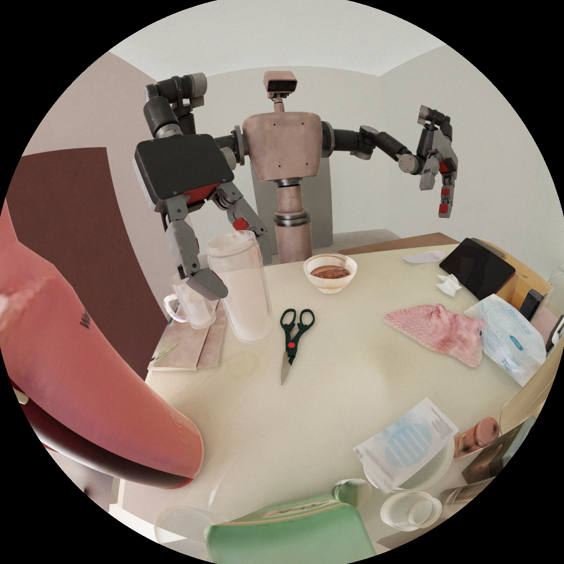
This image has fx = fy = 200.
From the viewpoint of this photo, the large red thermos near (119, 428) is 10.2 cm away.
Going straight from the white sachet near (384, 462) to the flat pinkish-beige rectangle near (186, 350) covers 42.9 cm.
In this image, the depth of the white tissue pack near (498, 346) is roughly 22.8 cm.
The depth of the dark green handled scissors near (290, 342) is 40.3 cm.
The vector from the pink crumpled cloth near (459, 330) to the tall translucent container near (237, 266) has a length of 47.9 cm.
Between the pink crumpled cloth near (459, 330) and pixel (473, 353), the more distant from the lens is the pink crumpled cloth near (459, 330).
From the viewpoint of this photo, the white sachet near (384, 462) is 13.6 cm away.
